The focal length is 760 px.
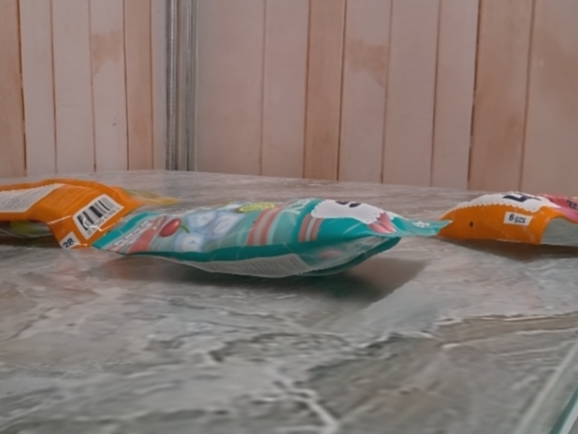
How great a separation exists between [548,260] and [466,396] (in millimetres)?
263

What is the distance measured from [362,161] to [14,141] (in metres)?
0.454

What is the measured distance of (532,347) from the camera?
283mm

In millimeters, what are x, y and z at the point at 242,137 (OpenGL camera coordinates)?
(-69, 118, -1135)

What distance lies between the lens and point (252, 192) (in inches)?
32.43

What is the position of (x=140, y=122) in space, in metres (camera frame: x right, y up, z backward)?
(-0.218, 0.138, -1.117)

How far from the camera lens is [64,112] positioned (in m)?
0.990

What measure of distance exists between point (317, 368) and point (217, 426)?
0.188 ft

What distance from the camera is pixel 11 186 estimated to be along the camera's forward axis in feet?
1.681

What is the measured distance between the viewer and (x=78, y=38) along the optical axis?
100.6 cm

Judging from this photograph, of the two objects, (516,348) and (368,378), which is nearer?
(368,378)

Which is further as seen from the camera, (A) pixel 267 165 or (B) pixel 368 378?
(A) pixel 267 165

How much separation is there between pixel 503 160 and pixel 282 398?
796mm

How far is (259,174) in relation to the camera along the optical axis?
1.127 m

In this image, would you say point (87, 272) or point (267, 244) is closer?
point (267, 244)

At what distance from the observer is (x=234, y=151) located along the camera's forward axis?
44.97 inches

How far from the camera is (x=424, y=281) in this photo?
391 mm

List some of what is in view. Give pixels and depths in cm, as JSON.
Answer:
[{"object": "teal snack bag", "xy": [362, 231], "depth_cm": 32.9}, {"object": "orange snack bag", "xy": [46, 209], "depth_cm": 45.8}]
